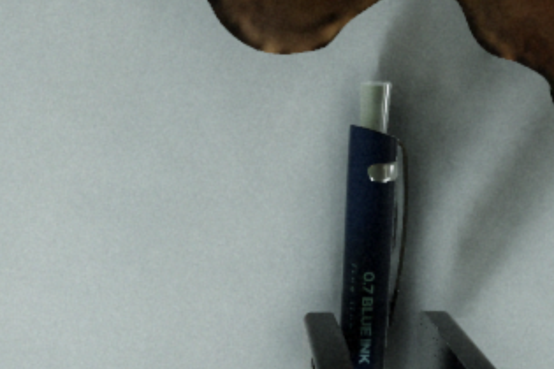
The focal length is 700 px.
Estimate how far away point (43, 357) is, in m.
0.179
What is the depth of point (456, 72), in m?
0.160
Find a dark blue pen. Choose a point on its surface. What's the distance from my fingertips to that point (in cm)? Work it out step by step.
Where the fingertips would meet: at (373, 349), depth ≈ 17.0 cm
Dark blue pen: at (371, 167), depth ≈ 15.4 cm
Forward = object depth − fingertip depth = 15.4 − 17.0 = -1.6 cm
Right of the fingertips ≈ -0.4 cm
Down from the fingertips ≈ -4.2 cm
Straight-line distance = √(forward² + right² + down²) = √((-1.6)² + (-0.4)² + (-4.2)²) = 4.5 cm
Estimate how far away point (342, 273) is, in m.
0.166
